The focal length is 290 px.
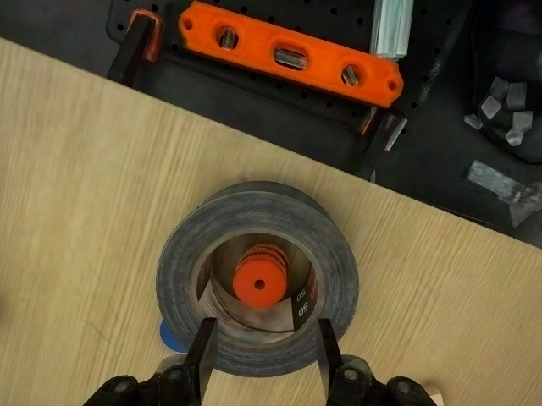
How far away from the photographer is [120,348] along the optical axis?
0.25 m

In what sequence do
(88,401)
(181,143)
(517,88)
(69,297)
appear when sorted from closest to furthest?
(88,401)
(181,143)
(69,297)
(517,88)

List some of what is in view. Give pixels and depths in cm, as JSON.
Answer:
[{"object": "grey tape roll", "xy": [185, 284], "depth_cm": 18.2}, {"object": "spirit level", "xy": [207, 32], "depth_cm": 25.0}]

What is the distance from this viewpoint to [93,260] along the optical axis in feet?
0.76

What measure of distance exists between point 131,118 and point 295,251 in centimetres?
15.4

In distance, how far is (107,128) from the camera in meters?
0.21

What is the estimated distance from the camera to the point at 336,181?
0.705ft

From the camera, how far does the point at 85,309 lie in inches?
9.46

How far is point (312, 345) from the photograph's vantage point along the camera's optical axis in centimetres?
18.9

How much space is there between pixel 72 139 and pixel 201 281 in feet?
0.46

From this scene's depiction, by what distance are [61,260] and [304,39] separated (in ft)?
0.88

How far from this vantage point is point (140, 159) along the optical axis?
0.21 meters

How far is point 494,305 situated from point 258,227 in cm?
21.1

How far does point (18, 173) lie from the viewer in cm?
21.9

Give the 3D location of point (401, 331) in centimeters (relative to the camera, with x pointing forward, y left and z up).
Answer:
(23.9, -10.9, -10.7)

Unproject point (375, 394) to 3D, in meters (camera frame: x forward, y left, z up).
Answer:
(0.112, -0.041, -0.075)

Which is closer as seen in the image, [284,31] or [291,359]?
[291,359]

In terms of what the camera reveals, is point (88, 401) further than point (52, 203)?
No
